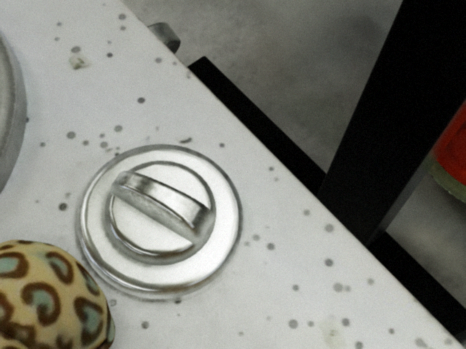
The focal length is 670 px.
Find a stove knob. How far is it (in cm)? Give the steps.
Location: (166, 217)
Opposite edges: (104, 213), (216, 213)
Apparent size = 216 - 104 = 112 px
True size ≈ 3.5 cm
Distance = focal length * true size / apparent size = 670 * 3.5 / 112 = 20.9 cm
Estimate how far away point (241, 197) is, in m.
0.23
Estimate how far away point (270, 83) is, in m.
0.95
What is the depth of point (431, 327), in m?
0.21
